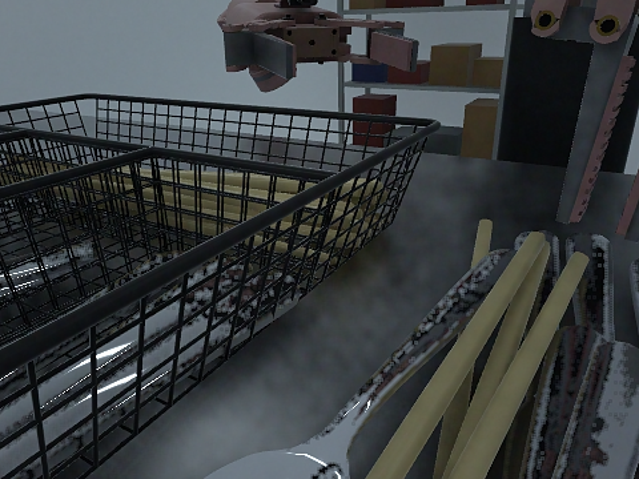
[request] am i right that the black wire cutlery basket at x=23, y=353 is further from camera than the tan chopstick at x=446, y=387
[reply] No.
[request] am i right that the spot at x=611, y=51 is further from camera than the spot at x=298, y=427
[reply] Yes.
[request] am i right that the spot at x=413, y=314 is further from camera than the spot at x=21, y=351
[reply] Yes.
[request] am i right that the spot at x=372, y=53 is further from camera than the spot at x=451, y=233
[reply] Yes.
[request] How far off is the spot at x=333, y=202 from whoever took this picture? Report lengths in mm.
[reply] 159 millimeters.
